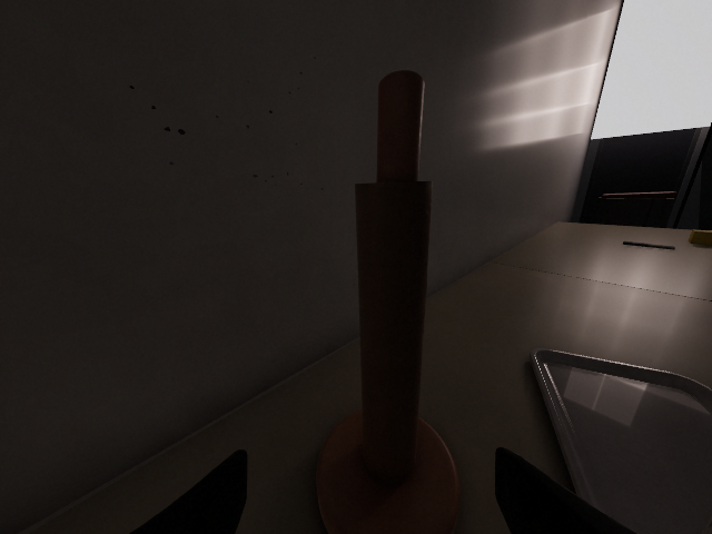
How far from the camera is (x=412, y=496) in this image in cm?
20.3

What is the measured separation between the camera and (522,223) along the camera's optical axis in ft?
3.560

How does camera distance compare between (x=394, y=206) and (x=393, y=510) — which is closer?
(x=394, y=206)

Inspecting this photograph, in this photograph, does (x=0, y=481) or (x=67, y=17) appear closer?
(x=67, y=17)

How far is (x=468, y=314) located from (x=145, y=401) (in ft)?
1.752

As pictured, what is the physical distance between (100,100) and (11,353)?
19.8 centimetres

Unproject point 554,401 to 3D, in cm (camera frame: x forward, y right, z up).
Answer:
(30.4, 24.4, -16.5)

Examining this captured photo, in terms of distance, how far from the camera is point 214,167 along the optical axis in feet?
0.808

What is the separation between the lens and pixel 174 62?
8.31 inches

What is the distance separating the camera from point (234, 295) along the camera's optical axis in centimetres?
28.5

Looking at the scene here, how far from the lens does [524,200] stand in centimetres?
104.0

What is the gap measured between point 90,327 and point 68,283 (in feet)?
0.134

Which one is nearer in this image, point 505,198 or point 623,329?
point 623,329

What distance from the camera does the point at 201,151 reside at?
0.237 m

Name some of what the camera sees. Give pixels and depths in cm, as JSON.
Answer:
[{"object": "brown cardboard tube", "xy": [381, 217], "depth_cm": 14.5}]

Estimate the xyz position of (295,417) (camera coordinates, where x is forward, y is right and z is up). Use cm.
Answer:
(30.1, -7.4, -18.3)

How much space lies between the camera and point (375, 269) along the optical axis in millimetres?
157

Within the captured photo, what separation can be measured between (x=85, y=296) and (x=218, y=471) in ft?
0.699
